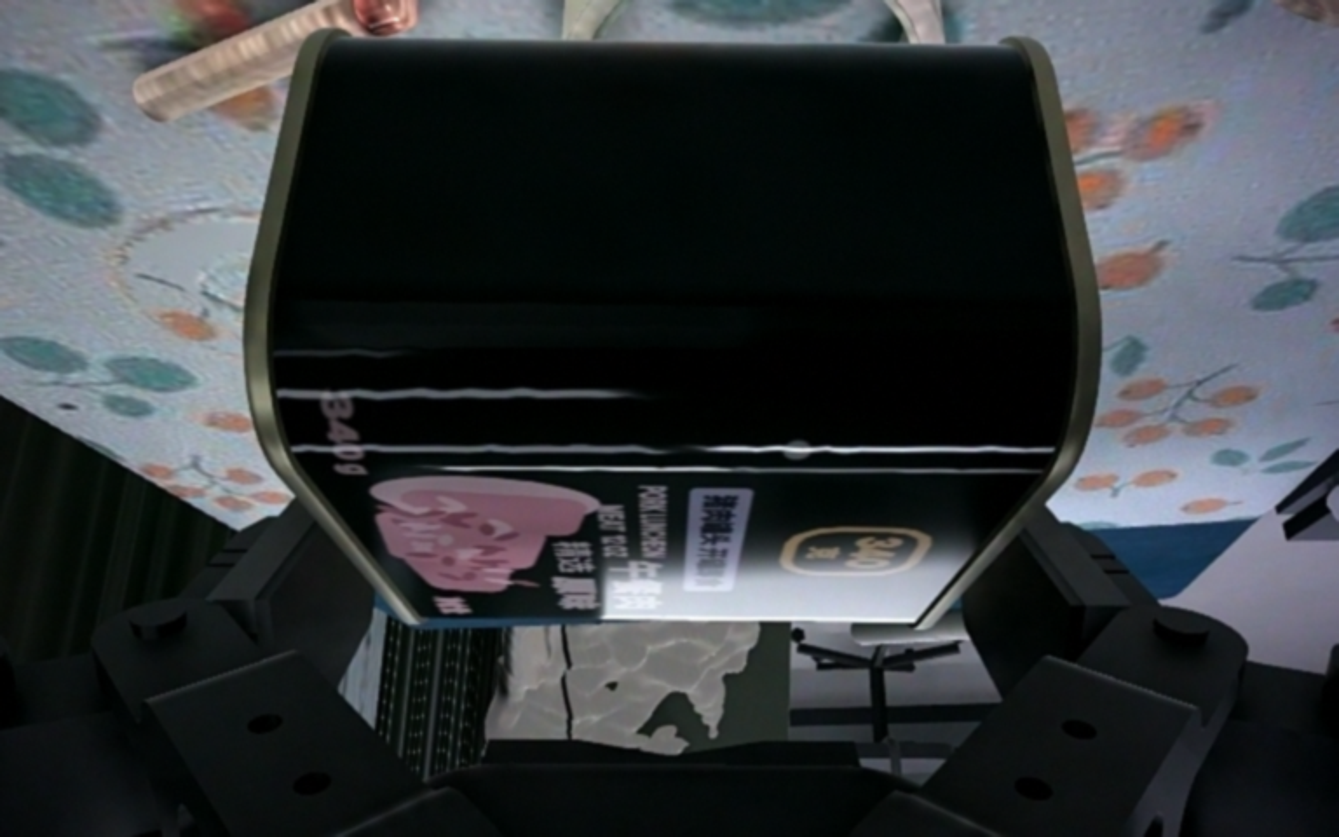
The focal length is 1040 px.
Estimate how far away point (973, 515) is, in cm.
12.2
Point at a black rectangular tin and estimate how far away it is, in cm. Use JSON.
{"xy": [649, 241], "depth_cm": 10.6}
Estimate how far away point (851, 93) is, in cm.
11.5
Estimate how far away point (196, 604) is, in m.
0.106
